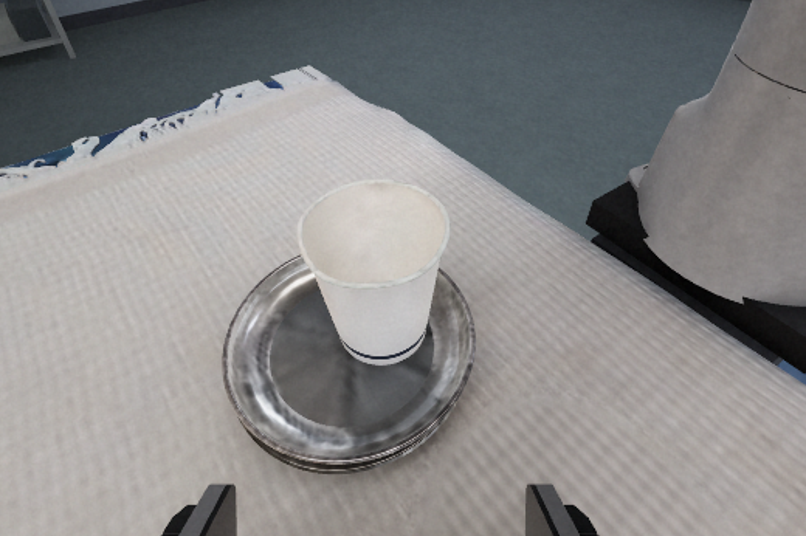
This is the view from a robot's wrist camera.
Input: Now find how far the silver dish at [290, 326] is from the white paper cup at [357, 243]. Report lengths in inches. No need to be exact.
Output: 3 in
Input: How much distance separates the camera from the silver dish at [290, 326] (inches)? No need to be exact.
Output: 11 in
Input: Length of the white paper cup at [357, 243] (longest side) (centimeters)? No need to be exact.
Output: 9 cm
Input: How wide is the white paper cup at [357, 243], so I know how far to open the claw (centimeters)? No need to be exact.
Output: 7 cm
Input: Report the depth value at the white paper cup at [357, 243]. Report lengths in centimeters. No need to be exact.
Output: 28 cm
